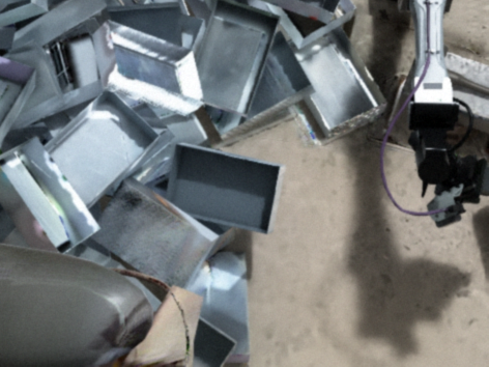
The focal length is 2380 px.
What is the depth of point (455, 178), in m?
4.220
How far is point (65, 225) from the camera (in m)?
4.307
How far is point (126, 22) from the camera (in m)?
4.528
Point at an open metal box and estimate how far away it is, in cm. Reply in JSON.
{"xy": [235, 200], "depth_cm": 443.0}
